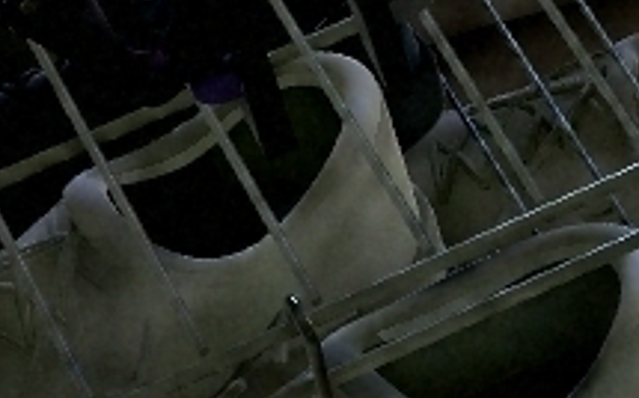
**Question:** So how far away from us is the spot at pixel <393, 93> in this picture?
**Answer:** In camera coordinates, the spot at pixel <393, 93> has a depth of 1.36 m.

**Question:** Is the spot at pixel <16, 141> more than 1 m from where the picture was taken?
**Answer:** Yes.

**Question:** Find the distance between the spot at pixel <408, 215> and the camera.
**Answer:** Looking through the camera, the spot at pixel <408, 215> is about 1.43 m away.

**Question:** Find the real distance, not the image one, between the spot at pixel <393, 93> and the spot at pixel <16, 141>.
**Answer:** Straight-line distance, the spot at pixel <393, 93> to the spot at pixel <16, 141>: 0.65 m.

**Question:** Let me check the distance from the spot at pixel <542, 203> to the spot at pixel <1, 304>.
**Answer:** The real-world distance between the spot at pixel <542, 203> and the spot at pixel <1, 304> is approximately 0.53 m.

**Question:** camera to the spot at pixel <518, 248> longer than camera to the spot at pixel <542, 203>?
**Answer:** Yes.

**Question:** Distance of the spot at pixel <1, 304> from the lens?
**Answer:** From where the picture was taken, the spot at pixel <1, 304> is about 1.93 m away.

**Question:** What's the range from the camera to the spot at pixel <280, 265>?
**Answer:** The spot at pixel <280, 265> appears at a camera distance of 1.93 m.

